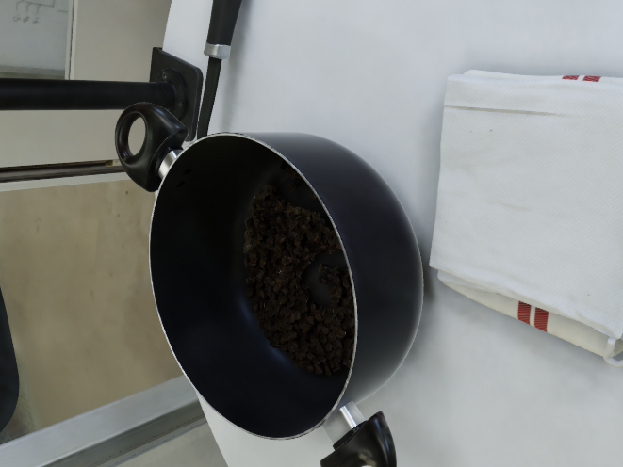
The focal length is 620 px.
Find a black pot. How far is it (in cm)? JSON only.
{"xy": [377, 227], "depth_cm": 43.2}
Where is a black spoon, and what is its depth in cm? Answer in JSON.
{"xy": [229, 13], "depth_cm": 55.2}
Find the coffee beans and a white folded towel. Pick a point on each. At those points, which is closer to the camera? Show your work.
Coffee beans: pixel (262, 229), depth ≈ 58.2 cm
White folded towel: pixel (598, 244), depth ≈ 37.2 cm
Compare the depths: 37.2 < 58.2
Closer to the camera: white folded towel
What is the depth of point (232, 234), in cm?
61.3
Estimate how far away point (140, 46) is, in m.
1.695
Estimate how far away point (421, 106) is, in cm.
46.6
